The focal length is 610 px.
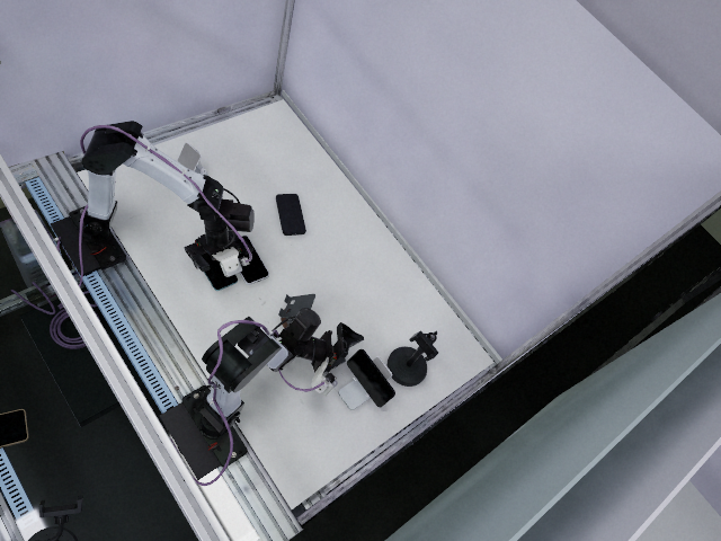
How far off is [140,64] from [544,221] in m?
1.163

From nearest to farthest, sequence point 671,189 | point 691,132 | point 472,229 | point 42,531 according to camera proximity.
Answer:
point 691,132 < point 671,189 < point 42,531 < point 472,229

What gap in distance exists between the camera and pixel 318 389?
1464 millimetres

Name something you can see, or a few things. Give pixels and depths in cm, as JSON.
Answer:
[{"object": "black phone stand", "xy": [400, 362], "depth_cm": 167.9}]

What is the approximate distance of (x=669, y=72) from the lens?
1.472 meters

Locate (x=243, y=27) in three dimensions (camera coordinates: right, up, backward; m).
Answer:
(-0.345, 0.718, -1.812)

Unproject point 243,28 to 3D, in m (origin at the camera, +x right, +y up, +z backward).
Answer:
(-0.346, 0.716, -1.815)

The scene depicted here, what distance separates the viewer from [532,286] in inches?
60.87

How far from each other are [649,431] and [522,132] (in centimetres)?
68.2

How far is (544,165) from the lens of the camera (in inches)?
53.18

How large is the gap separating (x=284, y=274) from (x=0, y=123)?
2.714 feet

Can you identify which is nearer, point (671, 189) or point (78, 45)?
point (671, 189)

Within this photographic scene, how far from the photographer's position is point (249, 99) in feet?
6.771

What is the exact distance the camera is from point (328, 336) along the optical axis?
1521 millimetres

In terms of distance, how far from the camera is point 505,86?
52.89 inches

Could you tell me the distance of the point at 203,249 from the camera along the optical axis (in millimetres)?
1585

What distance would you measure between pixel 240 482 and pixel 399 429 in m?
0.424
